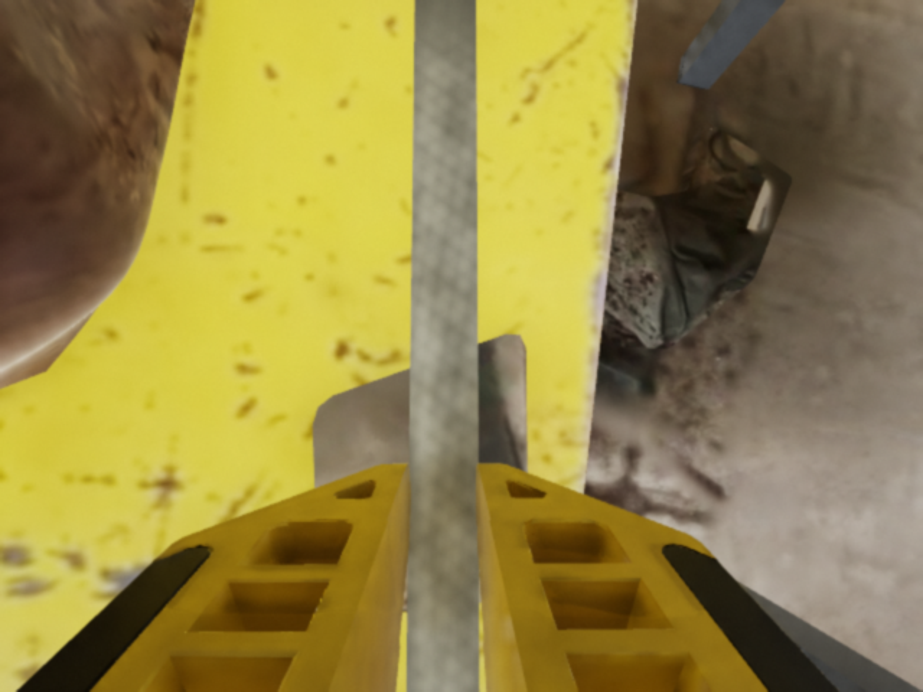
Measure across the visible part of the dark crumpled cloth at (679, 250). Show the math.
Physical span ≈ 30.5 cm
Opposite edges: (642, 347), (725, 132)
Span in pixels = √((725 - 642)² + (347 - 132)²) = 230 px
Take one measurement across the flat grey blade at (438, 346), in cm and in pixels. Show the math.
Physical span ≈ 1.2 cm
Opposite edges: (411, 346), (477, 346)
Span in pixels = 477 - 411 = 66 px
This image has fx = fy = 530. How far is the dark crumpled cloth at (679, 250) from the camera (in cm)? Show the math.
Distance from the camera = focal length × physical span / span in pixels = 530 × 30.5 / 230 = 70.3 cm
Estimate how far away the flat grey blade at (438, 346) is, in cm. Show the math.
Distance from the camera = focal length × physical span / span in pixels = 530 × 1.2 / 66 = 9.6 cm
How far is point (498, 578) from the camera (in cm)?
6.1
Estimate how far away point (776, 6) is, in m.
0.568
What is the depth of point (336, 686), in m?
0.045
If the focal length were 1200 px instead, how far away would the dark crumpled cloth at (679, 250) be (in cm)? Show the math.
Distance from the camera = focal length × physical span / span in pixels = 1200 × 30.5 / 230 = 159.1 cm
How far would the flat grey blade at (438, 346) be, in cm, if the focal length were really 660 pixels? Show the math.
Distance from the camera = focal length × physical span / span in pixels = 660 × 1.2 / 66 = 12.0 cm
